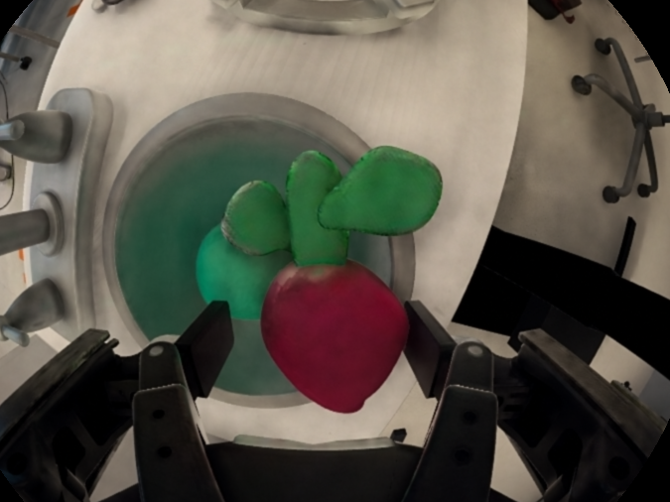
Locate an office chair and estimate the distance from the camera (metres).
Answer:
(609, 192), 0.542 metres

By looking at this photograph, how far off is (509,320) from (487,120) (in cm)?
69.2

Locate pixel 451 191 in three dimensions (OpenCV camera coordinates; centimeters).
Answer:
(5.4, -2.7, 11.3)

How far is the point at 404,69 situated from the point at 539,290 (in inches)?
13.93

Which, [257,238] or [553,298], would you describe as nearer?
[257,238]

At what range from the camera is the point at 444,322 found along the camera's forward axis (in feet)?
0.420

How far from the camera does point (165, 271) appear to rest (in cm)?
14.6

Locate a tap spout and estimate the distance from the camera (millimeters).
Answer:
[22,227], 63 millimeters

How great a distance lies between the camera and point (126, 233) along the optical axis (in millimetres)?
114

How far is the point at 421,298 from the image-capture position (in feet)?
0.406

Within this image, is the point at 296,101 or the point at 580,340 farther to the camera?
the point at 580,340

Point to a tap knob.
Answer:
(47,302)

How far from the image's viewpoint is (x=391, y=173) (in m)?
0.079

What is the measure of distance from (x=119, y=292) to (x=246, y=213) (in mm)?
93

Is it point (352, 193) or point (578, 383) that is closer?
point (578, 383)

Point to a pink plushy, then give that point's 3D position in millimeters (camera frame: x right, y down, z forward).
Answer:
(360, 326), at (9, 25, 84)

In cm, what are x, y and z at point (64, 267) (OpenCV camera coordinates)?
(-15.1, 0.8, 9.3)

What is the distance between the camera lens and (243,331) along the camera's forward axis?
16.6 centimetres

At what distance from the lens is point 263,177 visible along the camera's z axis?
0.153m

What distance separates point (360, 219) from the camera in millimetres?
87

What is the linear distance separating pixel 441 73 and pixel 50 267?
23.9 centimetres
